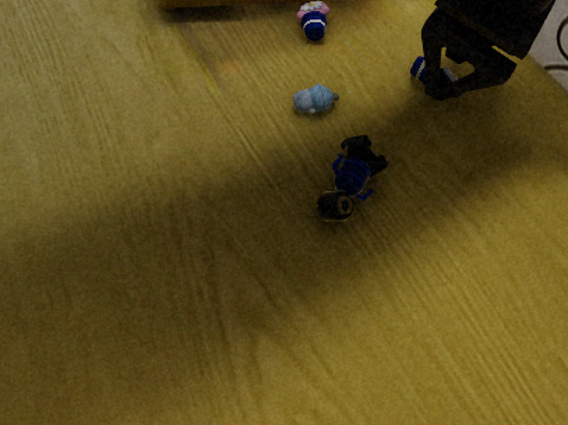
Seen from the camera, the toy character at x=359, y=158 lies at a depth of thirty-seven centimetres.
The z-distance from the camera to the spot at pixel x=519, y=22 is thirty-two centimetres.
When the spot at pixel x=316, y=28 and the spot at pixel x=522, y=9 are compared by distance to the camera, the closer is the spot at pixel x=522, y=9.
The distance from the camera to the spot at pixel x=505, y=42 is thirty-one centimetres.
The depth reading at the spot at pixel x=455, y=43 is thirty-four centimetres.
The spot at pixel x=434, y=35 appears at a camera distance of thirty-four centimetres.
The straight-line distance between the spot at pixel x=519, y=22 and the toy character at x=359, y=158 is fourteen centimetres.
